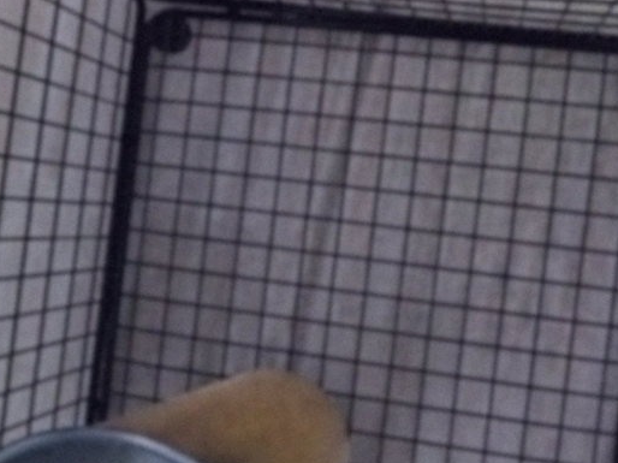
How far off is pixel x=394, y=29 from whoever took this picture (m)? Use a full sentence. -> Along the camera's viewing axis, pixel x=394, y=29 is 0.235 m out.
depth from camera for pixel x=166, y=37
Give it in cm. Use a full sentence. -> Pixel x=166, y=37 sits 26.1 cm from the camera.
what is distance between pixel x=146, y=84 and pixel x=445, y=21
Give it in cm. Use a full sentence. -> The vector from pixel x=146, y=84 to pixel x=445, y=21 has a length of 11.9 cm.
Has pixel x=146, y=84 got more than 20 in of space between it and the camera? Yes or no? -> no
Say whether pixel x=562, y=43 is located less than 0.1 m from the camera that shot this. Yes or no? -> no
